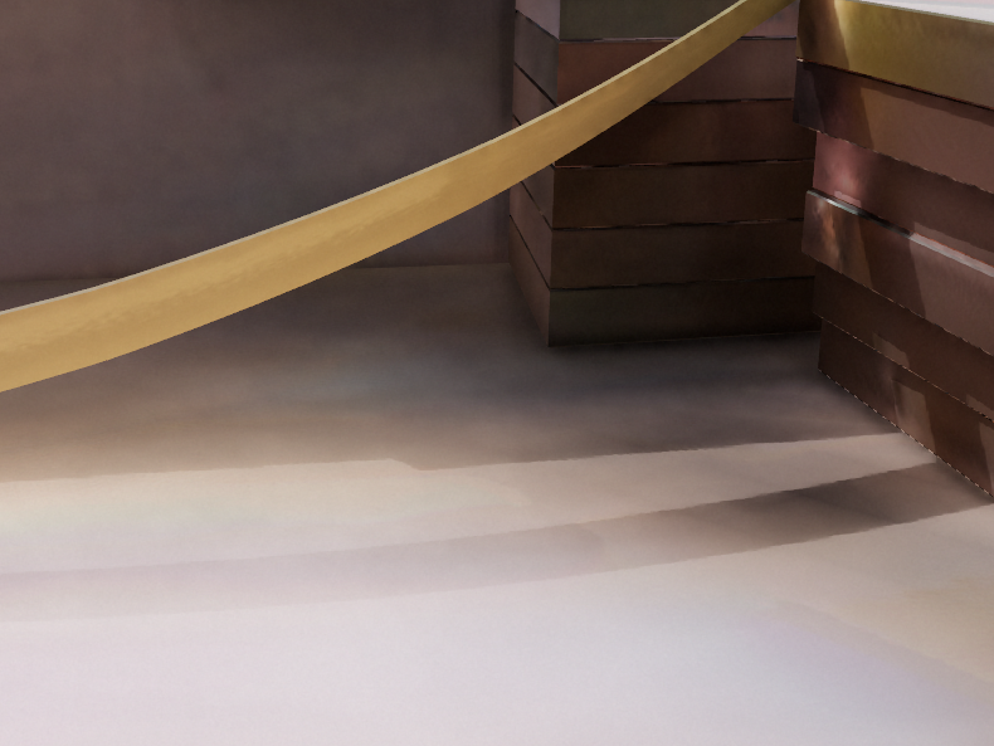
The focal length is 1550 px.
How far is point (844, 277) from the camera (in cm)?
44.8
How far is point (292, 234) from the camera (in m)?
0.350
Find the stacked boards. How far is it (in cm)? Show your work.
Position in the image: (593, 198)
Edges: (668, 163), (669, 223)
Span in pixels = sqrt((669 - 668)**2 + (223 - 163)**2) = 60 px
True span ~ 1.9 cm
Distance = focal length * true span / span in pixels = 1550 * 1.9 / 60 = 49.1 cm
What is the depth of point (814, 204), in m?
0.452
